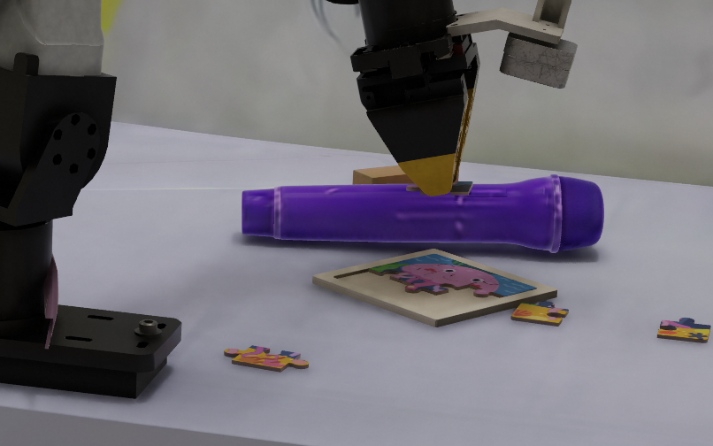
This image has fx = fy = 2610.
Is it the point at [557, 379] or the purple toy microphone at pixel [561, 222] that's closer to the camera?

point at [557, 379]

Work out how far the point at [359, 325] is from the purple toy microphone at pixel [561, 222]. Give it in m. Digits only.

0.21

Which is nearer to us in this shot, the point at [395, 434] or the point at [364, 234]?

point at [395, 434]

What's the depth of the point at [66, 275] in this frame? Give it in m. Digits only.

1.61

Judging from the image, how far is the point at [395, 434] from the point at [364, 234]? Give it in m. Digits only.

0.35

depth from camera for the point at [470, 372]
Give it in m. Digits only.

1.47

